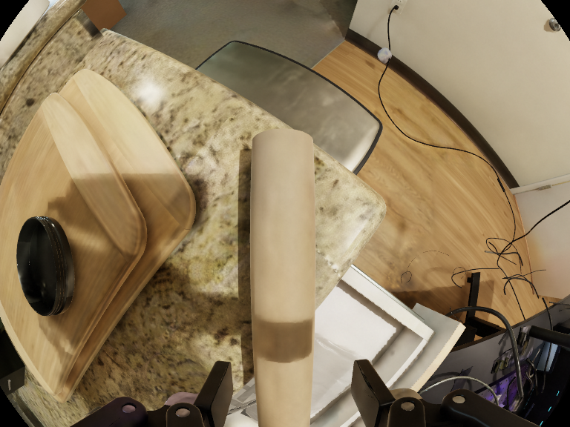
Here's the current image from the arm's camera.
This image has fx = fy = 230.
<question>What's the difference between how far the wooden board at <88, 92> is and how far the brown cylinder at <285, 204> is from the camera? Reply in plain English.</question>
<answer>Around 4.0 cm, I think.</answer>
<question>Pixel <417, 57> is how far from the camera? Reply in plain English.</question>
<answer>Somewhere near 93.7 cm.</answer>
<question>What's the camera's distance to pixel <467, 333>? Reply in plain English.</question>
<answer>That's 80.4 cm.</answer>
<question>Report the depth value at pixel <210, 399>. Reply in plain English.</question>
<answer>It's about 6.1 cm away.</answer>
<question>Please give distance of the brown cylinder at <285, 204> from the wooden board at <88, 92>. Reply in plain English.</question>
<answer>I get 28.1 cm.</answer>
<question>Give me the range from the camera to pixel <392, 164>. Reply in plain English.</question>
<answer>Somewhere near 107.7 cm.</answer>
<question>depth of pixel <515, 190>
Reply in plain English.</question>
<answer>The depth is 103.6 cm.</answer>
